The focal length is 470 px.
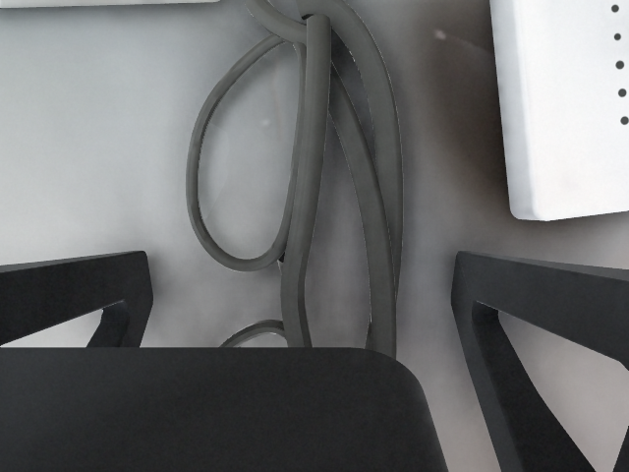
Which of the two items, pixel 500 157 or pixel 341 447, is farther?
pixel 500 157

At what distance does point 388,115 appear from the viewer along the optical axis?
10.1cm

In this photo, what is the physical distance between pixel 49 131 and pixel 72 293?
5.6 cm

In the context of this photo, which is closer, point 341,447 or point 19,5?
point 341,447

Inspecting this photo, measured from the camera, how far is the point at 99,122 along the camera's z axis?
114 mm

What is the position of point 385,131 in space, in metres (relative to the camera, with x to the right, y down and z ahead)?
(0.016, -0.023, 0.102)

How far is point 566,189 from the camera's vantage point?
0.102 m

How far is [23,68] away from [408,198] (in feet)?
0.327

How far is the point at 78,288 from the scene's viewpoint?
80 mm

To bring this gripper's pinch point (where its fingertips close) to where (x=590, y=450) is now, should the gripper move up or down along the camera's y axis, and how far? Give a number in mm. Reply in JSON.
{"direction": "down", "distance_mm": 45}

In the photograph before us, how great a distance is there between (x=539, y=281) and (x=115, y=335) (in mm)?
82

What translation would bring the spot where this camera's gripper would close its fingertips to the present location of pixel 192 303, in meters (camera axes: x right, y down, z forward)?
(-0.028, 0.007, 0.003)

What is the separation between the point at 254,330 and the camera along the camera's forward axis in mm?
105

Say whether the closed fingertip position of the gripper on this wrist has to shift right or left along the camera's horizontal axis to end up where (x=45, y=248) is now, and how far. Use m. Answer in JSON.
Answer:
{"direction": "left", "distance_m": 0.064}

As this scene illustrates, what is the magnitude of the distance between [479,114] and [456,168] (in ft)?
0.047

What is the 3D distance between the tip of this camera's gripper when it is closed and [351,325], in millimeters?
18

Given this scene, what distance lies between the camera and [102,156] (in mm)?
115

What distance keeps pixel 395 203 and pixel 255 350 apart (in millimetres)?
76

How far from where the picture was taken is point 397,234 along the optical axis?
0.104 m

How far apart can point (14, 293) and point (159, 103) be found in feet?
0.210

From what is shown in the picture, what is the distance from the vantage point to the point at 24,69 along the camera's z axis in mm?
114

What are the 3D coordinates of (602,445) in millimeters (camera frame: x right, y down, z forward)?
(74, 54, 119)

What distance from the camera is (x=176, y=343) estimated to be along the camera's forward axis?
11.8 centimetres

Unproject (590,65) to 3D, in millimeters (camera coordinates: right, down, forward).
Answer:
(59, -37, 100)
